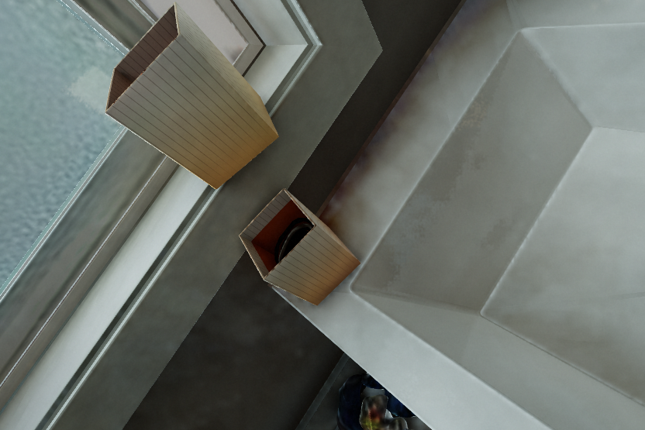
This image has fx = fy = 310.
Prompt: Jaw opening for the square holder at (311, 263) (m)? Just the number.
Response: 0.104

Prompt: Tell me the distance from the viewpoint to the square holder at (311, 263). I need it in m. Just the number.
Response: 0.274

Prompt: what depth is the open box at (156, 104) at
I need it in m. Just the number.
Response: 0.201

